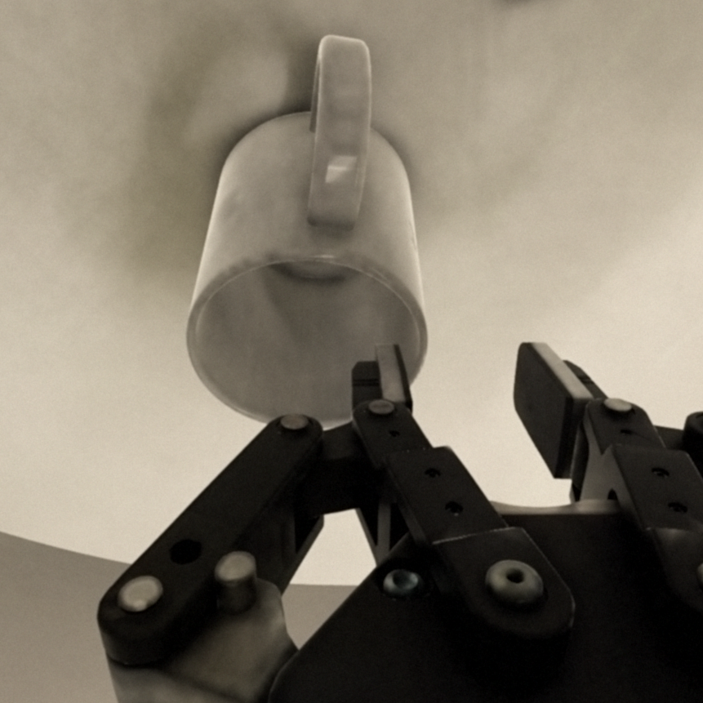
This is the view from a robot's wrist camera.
The white mug at (258,319) lies at roughly 249 millimetres from the camera.
The 3D distance between the white mug at (258,319) and the spot at (247,73) comes to 95 millimetres.
The spot at (229,666) has a depth from the camera of 76 millimetres.
Measured from the camera, the spot at (300,238) is 172 millimetres away.
